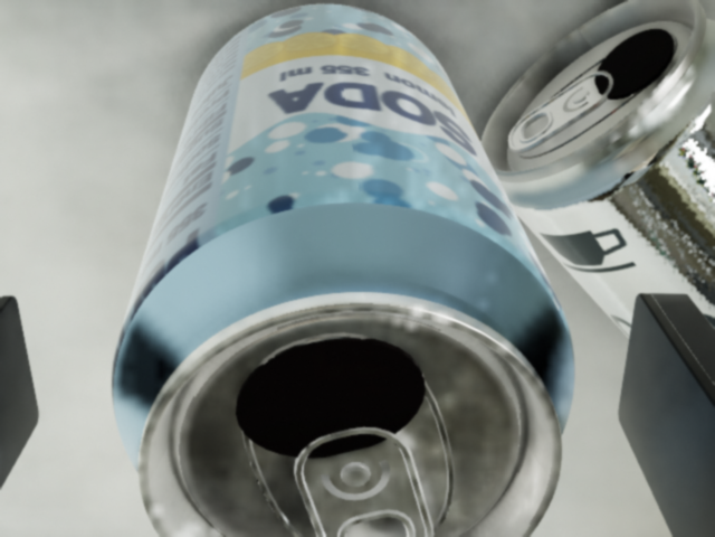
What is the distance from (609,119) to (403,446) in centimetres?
9.3

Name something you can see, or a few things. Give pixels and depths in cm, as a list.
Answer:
- blue soda can (303, 237): 10.3 cm

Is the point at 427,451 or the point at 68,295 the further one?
the point at 68,295

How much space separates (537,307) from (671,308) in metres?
0.018

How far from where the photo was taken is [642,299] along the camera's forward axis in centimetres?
11.5

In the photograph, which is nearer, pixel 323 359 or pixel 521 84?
pixel 323 359

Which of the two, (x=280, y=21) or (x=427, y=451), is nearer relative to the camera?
(x=427, y=451)

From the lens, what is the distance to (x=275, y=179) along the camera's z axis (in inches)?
4.38

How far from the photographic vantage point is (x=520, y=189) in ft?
0.594

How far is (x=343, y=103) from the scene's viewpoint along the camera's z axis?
133 mm

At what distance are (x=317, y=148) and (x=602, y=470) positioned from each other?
0.196m

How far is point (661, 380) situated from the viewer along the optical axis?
10.8 centimetres

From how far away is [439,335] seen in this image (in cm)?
10.3

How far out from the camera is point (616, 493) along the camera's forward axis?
0.279 m

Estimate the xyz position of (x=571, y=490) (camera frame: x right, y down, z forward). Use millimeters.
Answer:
(70, 72, 278)

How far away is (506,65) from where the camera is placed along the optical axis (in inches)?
8.19

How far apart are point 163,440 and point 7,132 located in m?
0.129

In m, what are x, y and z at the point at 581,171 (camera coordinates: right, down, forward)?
(0.044, -0.019, 0.167)
